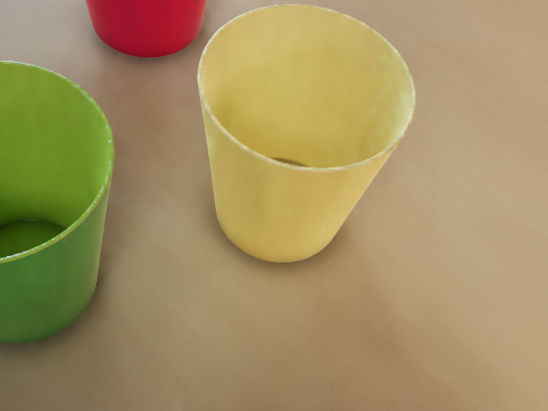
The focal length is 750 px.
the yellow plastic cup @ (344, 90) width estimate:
3 inches.
